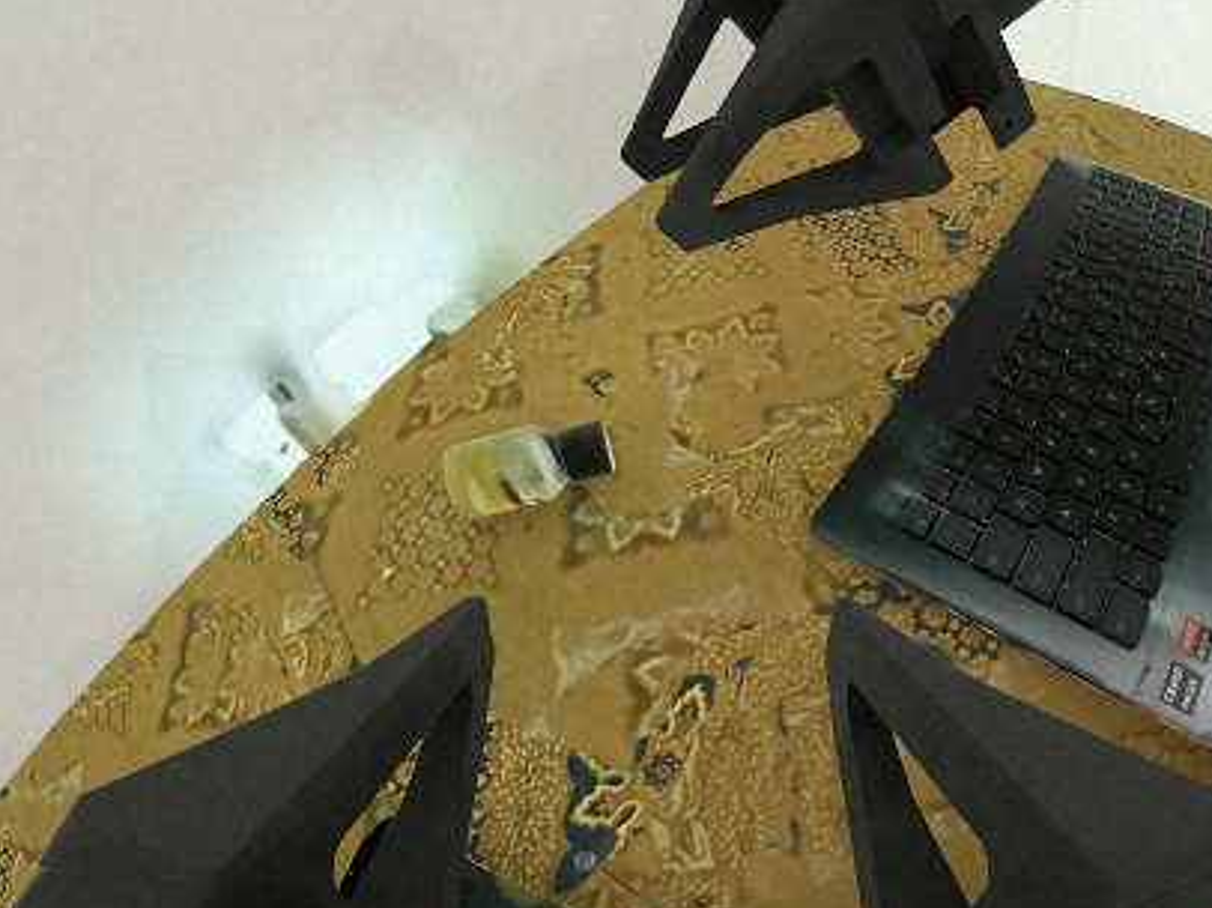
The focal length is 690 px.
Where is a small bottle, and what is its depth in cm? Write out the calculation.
Position in the image: (508, 485)
Endpoints: (448, 487), (560, 457)
Span in pixels = √((560 − 448)² + (487 − 457)²) = 116 px
Actual span ≈ 4.8 cm
Distance = focal length × actual span ÷ span in pixels = 690 × 4.8 ÷ 116 = 28.6 cm
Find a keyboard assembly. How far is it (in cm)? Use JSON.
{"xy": [1195, 437], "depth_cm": 24.1}
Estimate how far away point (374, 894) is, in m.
0.07
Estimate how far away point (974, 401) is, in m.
0.28
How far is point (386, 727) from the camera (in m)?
0.07
